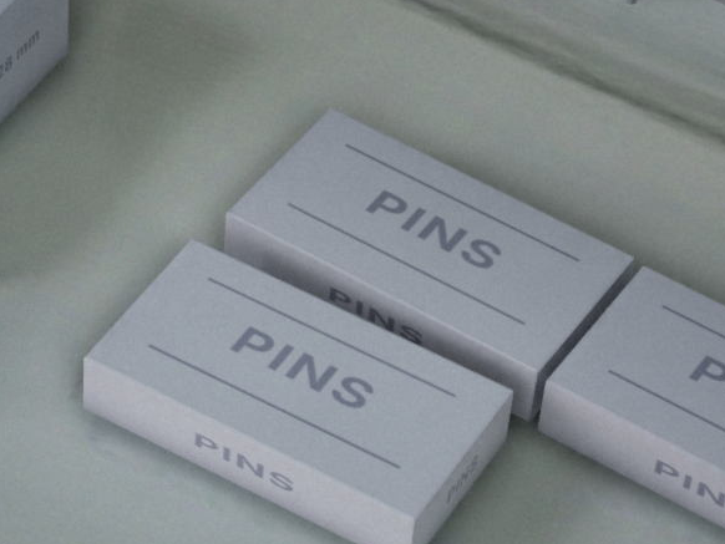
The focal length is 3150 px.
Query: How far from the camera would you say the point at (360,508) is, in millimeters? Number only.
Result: 543
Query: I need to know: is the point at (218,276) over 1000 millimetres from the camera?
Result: No.
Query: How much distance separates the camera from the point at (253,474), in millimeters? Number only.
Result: 553
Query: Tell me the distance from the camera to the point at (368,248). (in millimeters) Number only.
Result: 582
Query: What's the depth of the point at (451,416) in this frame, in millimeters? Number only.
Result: 555
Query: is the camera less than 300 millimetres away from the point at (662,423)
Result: No.
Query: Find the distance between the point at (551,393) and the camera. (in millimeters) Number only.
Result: 564
